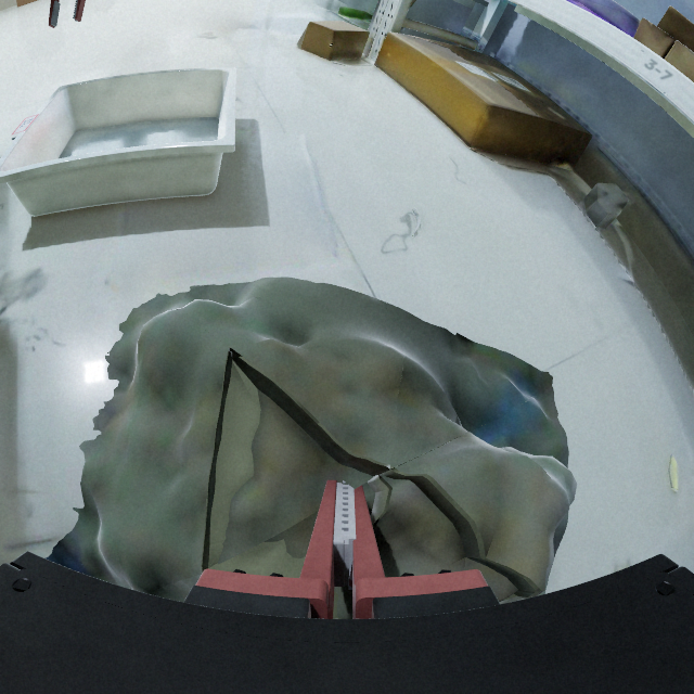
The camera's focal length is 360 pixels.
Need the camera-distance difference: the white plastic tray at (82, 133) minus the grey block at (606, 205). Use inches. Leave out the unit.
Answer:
-8.7
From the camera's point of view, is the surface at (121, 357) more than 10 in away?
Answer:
nope
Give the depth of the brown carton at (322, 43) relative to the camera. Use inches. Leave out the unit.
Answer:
27.1
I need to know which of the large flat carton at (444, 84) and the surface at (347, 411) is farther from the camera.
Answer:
large flat carton at (444, 84)
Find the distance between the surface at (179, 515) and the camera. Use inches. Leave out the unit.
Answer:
4.5
